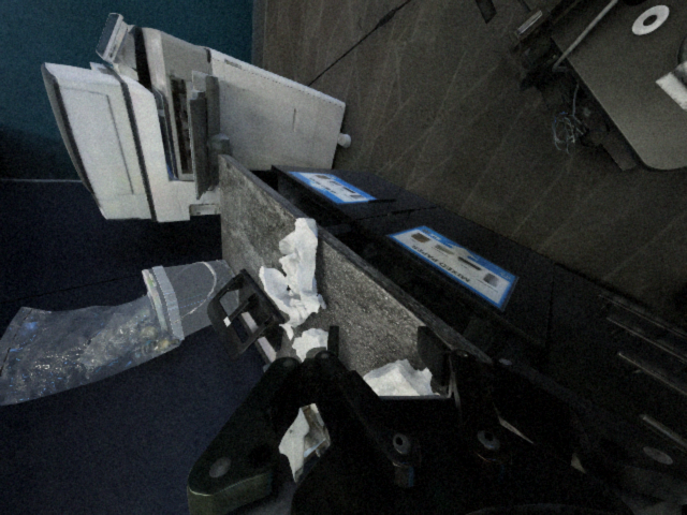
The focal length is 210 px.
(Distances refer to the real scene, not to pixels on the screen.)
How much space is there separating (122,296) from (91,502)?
2.164 feet

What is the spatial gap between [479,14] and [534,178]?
663mm

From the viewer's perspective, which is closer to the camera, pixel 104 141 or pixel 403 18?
pixel 104 141

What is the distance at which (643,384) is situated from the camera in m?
0.347

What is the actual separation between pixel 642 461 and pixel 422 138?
1.232 metres

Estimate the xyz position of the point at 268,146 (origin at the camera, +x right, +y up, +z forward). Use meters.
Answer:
(-0.384, 0.572, 1.106)

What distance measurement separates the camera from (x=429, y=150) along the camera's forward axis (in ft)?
3.450

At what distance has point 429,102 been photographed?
1005 millimetres

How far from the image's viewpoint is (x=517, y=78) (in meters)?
0.296

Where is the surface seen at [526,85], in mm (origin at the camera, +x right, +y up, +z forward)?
(257, 242, 301)

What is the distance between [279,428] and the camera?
8.7cm

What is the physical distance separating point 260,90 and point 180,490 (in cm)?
136.9

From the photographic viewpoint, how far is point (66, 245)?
1015 mm

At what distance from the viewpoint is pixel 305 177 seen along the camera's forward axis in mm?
785

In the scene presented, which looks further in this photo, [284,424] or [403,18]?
[403,18]

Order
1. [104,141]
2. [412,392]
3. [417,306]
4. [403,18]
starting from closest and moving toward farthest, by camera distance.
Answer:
[412,392] → [417,306] → [104,141] → [403,18]

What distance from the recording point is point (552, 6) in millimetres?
205

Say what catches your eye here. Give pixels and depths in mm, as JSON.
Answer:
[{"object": "cabinet door", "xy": [506, 293], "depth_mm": 467}, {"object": "crumpled white paper", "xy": [305, 241], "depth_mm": 406}, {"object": "translucent plastic bag", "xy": [128, 333], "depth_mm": 642}, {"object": "black desktop accessory", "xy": [232, 344], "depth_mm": 607}]
